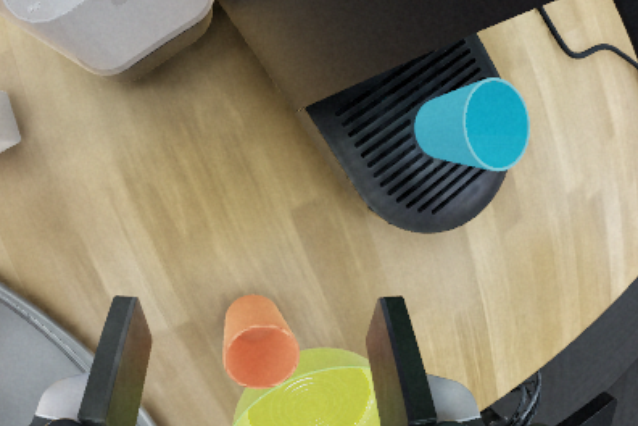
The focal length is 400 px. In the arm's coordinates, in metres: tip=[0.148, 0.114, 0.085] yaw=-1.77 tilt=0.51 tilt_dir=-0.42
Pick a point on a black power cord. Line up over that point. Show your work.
Black power cord: pixel (564, 49)
Where the gripper would land: (235, 227)
Gap right in the image ≈ 0.261 m
Gap up in the image ≈ 0.128 m
Image right, in the arm's axes = (cos(yaw), sin(yaw)) = (cos(-1.77), sin(-1.77)) = (-0.198, -0.980)
Image up, in the arm's axes = (-sin(yaw), cos(yaw)) = (0.980, -0.198)
Move = gap right × image right + gap up × image up = 0.261 × (-0.198, -0.980) + 0.128 × (0.980, -0.198) = (0.074, -0.281) m
Goal = tip + move = (0.148, 0.114) + (0.074, -0.281) = (0.222, -0.167) m
Length of the move = √(0.074² + (-0.281)²) = 0.291 m
Lined up already (within 0.02 m)? 0.291 ≥ 0.02, so no
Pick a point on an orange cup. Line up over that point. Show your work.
Orange cup: pixel (247, 360)
Where the gripper would land: (235, 227)
Gap right in the image ≈ 0.004 m
Gap up in the image ≈ -0.072 m
Image right, in the arm's axes = (cos(yaw), sin(yaw)) = (cos(-1.77), sin(-1.77)) = (-0.198, -0.980)
Image up, in the arm's axes = (-sin(yaw), cos(yaw)) = (0.980, -0.198)
Move = gap right × image right + gap up × image up = 0.004 × (-0.198, -0.980) + (-0.072) × (0.980, -0.198) = (-0.071, 0.010) m
Goal = tip + move = (0.148, 0.114) + (-0.071, 0.010) = (0.077, 0.124) m
Length of the move = √((-0.071)² + 0.010²) = 0.072 m
Lined up already (within 0.02 m)? 0.072 ≥ 0.02, so no
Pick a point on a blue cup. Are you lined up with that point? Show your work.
Blue cup: pixel (485, 120)
Where the gripper would land: (235, 227)
Gap right in the image ≈ 0.128 m
Gap up in the image ≈ 0.060 m
Image right, in the arm's axes = (cos(yaw), sin(yaw)) = (cos(-1.77), sin(-1.77)) = (-0.198, -0.980)
Image up, in the arm's axes = (-sin(yaw), cos(yaw)) = (0.980, -0.198)
Move = gap right × image right + gap up × image up = 0.128 × (-0.198, -0.980) + 0.060 × (0.980, -0.198) = (0.033, -0.137) m
Goal = tip + move = (0.148, 0.114) + (0.033, -0.137) = (0.181, -0.023) m
Length of the move = √(0.033² + (-0.137)²) = 0.141 m
Lined up (within 0.02 m)? 0.141 ≥ 0.02, so no
